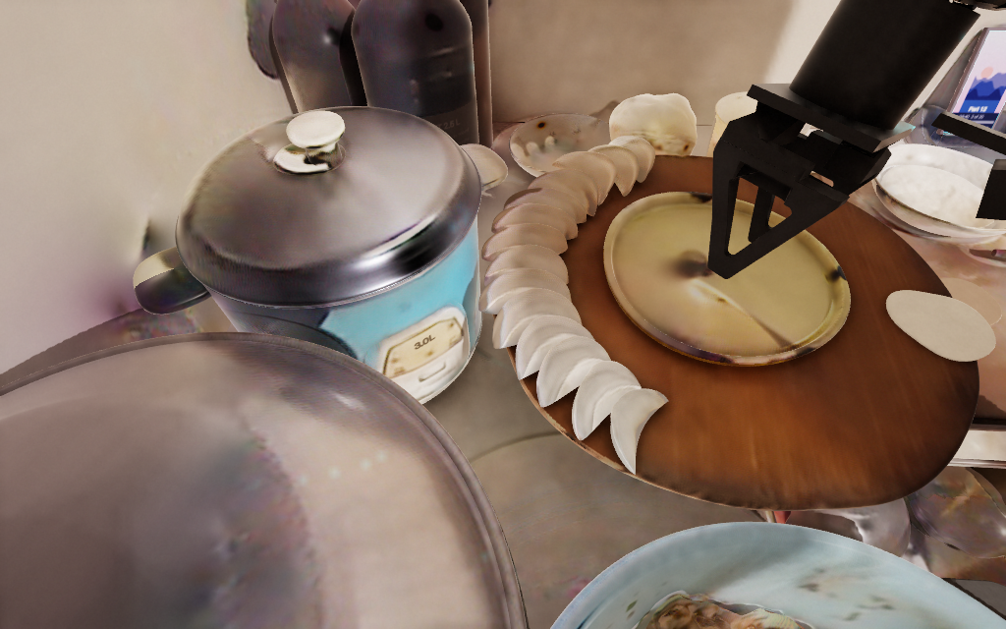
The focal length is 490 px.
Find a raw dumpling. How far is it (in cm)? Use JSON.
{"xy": [649, 400], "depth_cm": 34.8}
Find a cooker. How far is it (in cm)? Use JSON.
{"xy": [303, 233], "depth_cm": 35.0}
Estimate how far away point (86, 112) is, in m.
0.391
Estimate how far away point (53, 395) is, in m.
0.223
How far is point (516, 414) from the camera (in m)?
0.507
